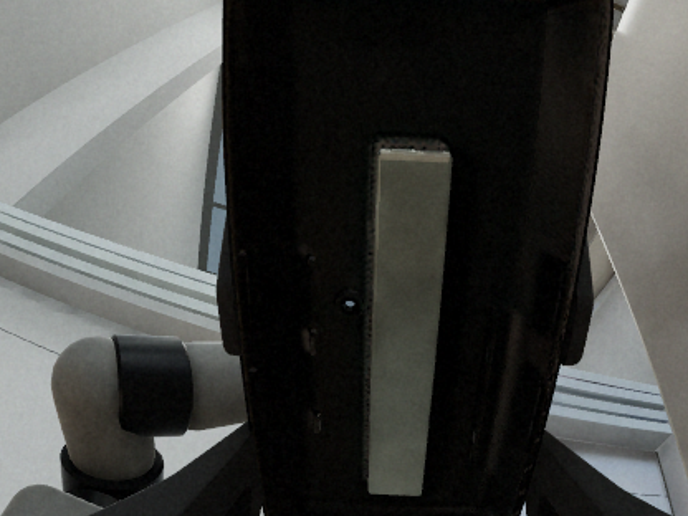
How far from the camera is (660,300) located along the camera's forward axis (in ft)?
0.755

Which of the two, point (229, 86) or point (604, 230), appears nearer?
point (229, 86)

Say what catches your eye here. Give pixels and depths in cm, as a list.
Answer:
- black rounded slab (460, 103): 8.2 cm

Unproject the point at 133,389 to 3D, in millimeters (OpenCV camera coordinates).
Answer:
(-165, 103, 389)

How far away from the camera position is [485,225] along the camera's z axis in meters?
0.090

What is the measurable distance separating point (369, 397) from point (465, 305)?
0.093ft

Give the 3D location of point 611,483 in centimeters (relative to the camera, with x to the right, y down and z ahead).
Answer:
(4.4, 3.9, 7.7)

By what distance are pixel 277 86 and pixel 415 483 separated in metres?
0.087

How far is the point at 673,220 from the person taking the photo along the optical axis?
23.3 cm

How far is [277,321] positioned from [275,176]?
0.091 ft

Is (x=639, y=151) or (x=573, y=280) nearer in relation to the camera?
(x=573, y=280)

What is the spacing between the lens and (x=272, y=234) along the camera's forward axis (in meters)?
0.093

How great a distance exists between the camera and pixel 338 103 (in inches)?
3.32

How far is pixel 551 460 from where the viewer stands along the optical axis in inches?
3.60

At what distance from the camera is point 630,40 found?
0.321m

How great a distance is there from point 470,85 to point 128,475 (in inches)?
17.05

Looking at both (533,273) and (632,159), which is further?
(632,159)

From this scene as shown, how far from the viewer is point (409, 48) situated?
79mm
